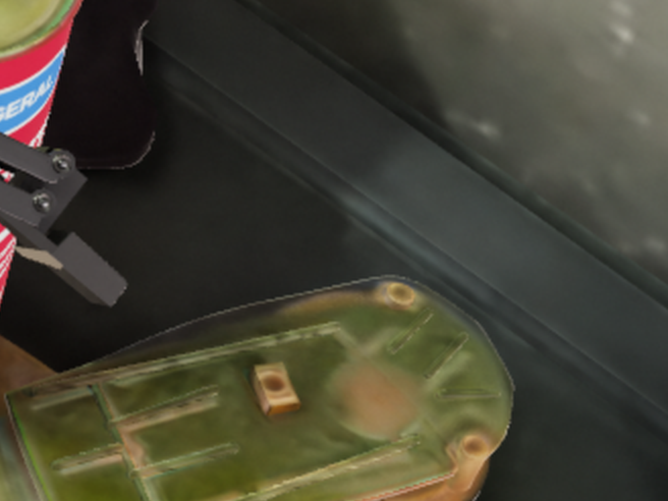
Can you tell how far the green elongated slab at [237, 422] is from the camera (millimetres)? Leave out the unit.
962
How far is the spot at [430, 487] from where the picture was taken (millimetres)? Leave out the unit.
979
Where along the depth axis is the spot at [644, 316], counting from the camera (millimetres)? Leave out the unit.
1073
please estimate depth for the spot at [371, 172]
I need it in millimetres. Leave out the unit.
1084
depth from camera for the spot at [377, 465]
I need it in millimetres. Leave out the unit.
963
